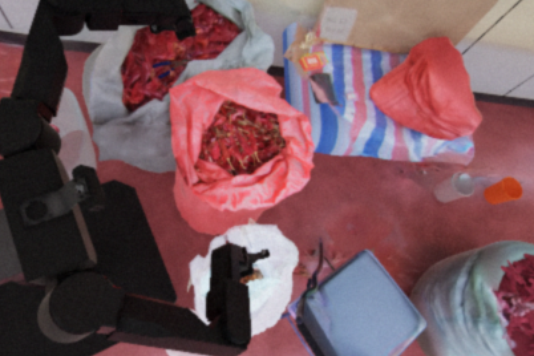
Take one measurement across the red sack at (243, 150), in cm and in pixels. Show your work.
Actual size ≈ 49.5 cm
Opposite edges: (172, 153), (314, 148)
Size in the image = √((314 − 172)² + (153 − 148)²) = 142 px
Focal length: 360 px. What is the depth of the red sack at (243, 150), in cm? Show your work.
Distance = focal length × actual size / size in the image = 360 × 49.5 / 142 = 125.5 cm
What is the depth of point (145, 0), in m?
0.993
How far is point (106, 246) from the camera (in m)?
1.384
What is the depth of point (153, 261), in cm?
140.5
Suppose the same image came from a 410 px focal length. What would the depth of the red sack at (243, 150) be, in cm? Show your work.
Distance = focal length × actual size / size in the image = 410 × 49.5 / 142 = 142.9 cm
